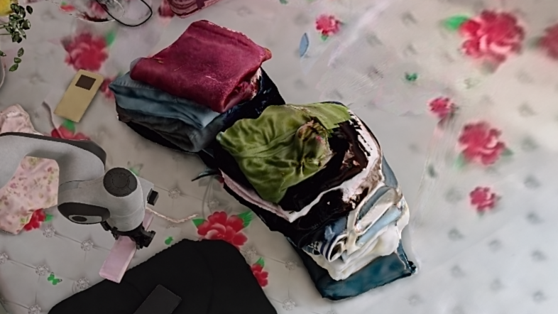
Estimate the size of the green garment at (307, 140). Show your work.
Physical size ≈ 31.0 cm
Edge pixels: (242, 182), (349, 114)
Size in pixels = √((349 − 242)² + (182 − 114)²) = 127 px
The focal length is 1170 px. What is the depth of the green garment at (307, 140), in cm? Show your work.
Depth = focal length × physical size ÷ size in pixels = 1170 × 31.0 ÷ 127 = 285.6 cm
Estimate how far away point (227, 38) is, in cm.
292.9
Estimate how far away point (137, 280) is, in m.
2.877
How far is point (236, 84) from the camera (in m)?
2.826
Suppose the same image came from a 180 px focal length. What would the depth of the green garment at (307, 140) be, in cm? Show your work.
Depth = focal length × physical size ÷ size in pixels = 180 × 31.0 ÷ 127 = 43.9 cm
